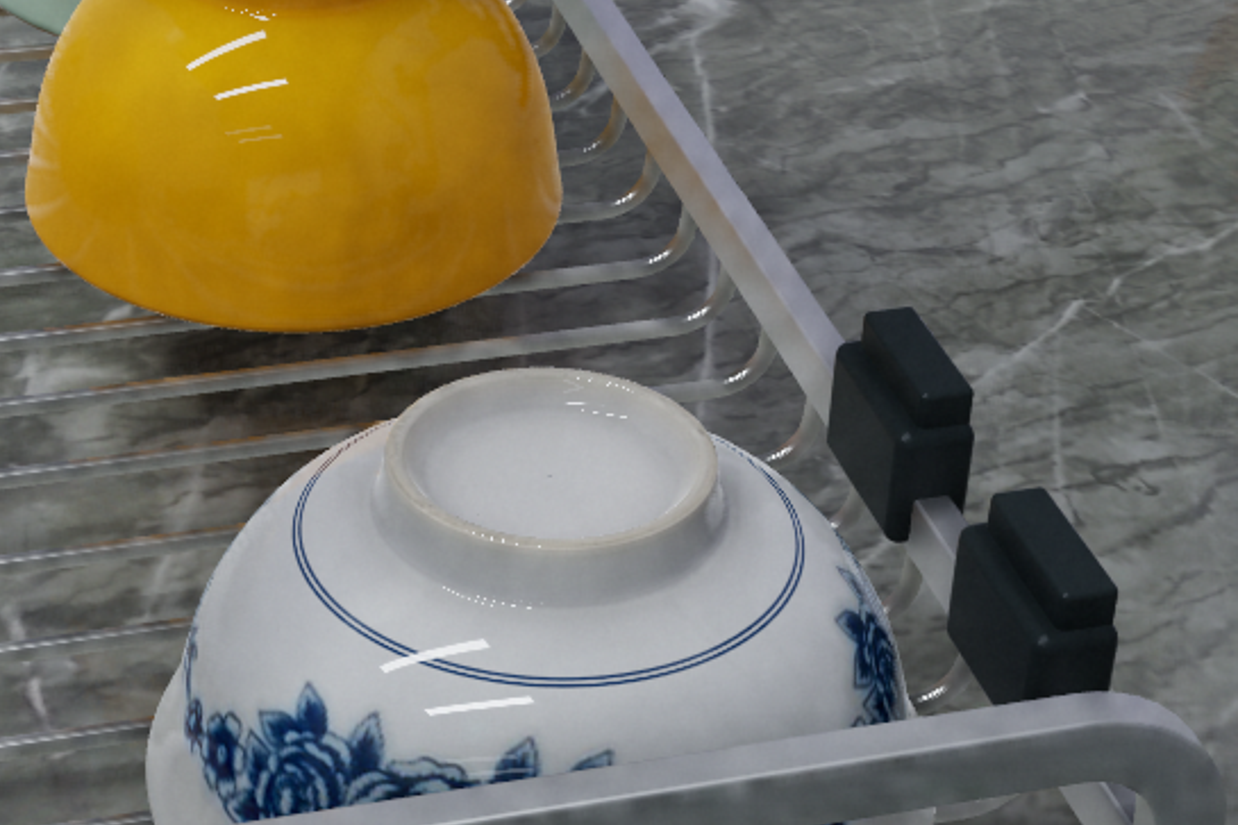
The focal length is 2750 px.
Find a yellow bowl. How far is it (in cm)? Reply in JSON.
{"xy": [403, 148], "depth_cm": 52.0}
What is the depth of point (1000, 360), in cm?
61.0
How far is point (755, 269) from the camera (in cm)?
50.5
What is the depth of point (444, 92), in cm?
52.4
